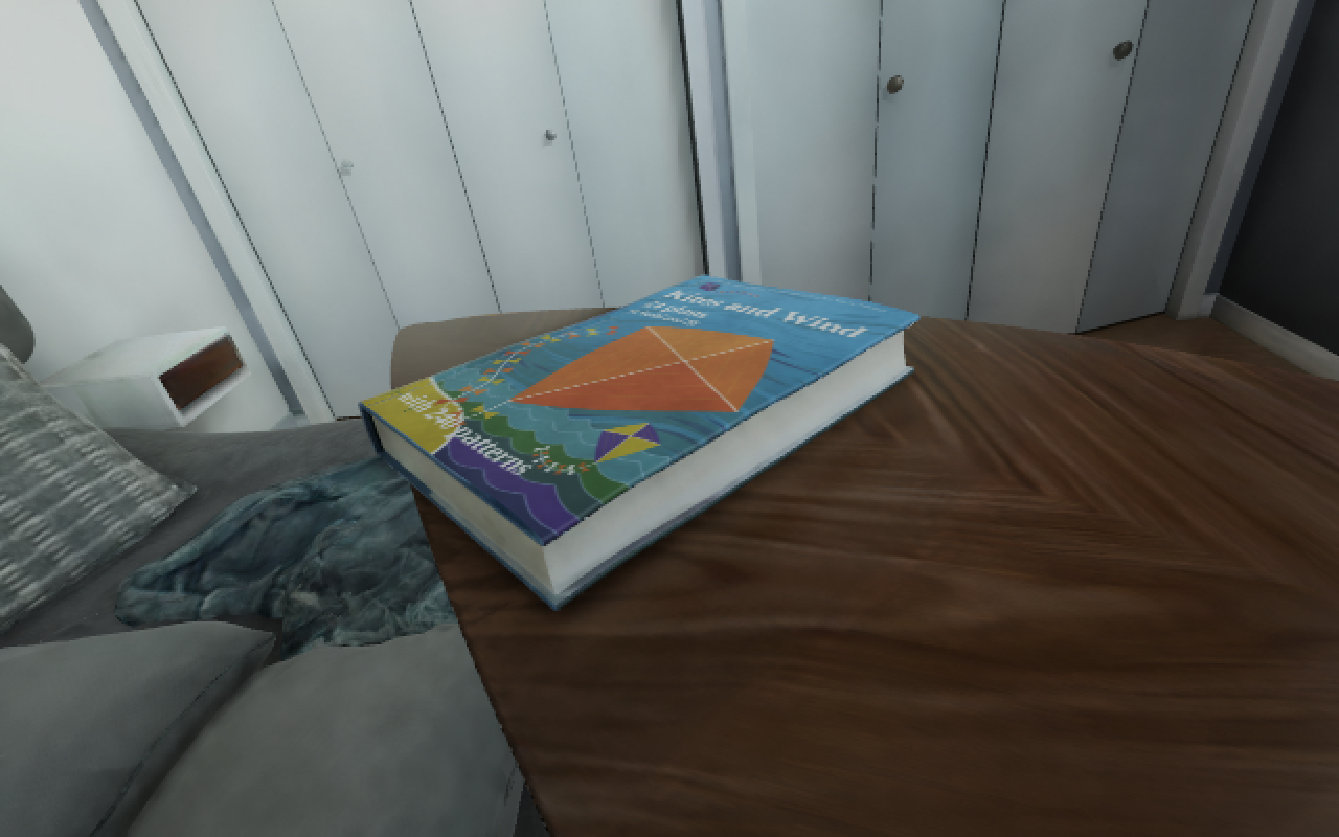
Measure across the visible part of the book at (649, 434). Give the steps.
Real size ≈ 23.7 cm
Edges: (441, 512), (903, 340)
Size in the image = √((903 - 441)² + (512 - 340)²) = 493 px
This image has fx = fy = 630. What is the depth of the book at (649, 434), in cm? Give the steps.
Depth = focal length · real size / size in the image = 630 · 23.7 / 493 = 30.3 cm
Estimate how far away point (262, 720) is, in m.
0.557
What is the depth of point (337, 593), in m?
0.827
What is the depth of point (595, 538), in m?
0.214
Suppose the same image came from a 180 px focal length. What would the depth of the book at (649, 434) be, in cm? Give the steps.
Depth = focal length · real size / size in the image = 180 · 23.7 / 493 = 8.7 cm
